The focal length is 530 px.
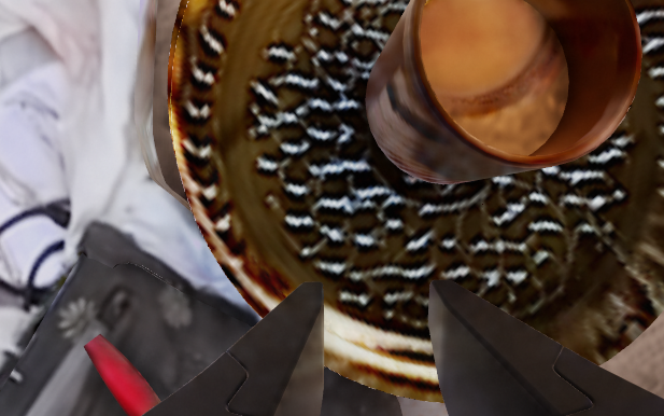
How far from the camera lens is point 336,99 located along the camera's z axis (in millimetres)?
192

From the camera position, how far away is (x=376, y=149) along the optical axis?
0.194m

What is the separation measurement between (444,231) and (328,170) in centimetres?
4.8

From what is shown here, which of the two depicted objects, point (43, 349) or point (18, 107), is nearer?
point (43, 349)

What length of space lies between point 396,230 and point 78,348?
0.384 ft

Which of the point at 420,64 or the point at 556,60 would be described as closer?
the point at 420,64

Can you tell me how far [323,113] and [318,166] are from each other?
0.063 ft

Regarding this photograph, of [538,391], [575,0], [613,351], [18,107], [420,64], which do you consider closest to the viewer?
[538,391]

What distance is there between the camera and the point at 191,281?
7.19 inches

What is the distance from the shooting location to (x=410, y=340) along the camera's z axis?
184mm

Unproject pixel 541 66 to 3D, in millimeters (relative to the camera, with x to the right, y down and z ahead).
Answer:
(64, -43, 164)

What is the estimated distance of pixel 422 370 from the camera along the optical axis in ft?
0.572

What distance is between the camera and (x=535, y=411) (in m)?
0.063

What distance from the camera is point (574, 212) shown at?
202mm

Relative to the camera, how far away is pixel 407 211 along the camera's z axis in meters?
0.194

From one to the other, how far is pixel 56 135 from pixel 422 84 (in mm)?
137

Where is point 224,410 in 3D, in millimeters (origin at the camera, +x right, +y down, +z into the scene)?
(-12, 23, 60)

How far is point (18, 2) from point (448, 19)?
15.9 centimetres

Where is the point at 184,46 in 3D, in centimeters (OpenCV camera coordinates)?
(-4.5, -4.9, 16.4)

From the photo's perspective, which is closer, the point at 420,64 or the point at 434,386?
the point at 420,64

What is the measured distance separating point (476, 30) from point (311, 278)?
9.4cm

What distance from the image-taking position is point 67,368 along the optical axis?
0.181 metres

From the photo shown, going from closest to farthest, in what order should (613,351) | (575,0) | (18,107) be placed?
1. (575,0)
2. (613,351)
3. (18,107)
